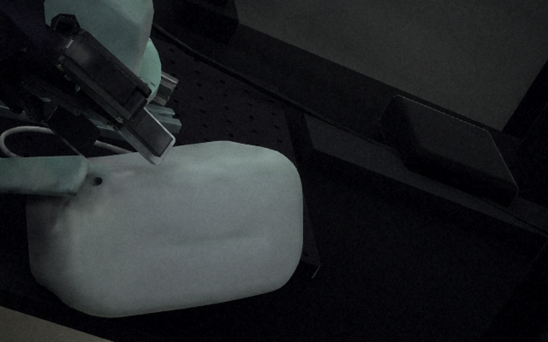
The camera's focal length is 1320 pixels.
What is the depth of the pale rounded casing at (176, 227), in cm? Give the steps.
Real size ~ 18.4 cm
Opposite edges: (28, 239), (303, 218)
Size in pixels = sqrt((303 - 28)**2 + (239 - 218)**2) = 276 px
Depth = focal length * real size / size in pixels = 1320 * 18.4 / 276 = 88.0 cm
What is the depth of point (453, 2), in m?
2.550
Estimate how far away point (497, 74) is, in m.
2.590
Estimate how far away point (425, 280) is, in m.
1.119
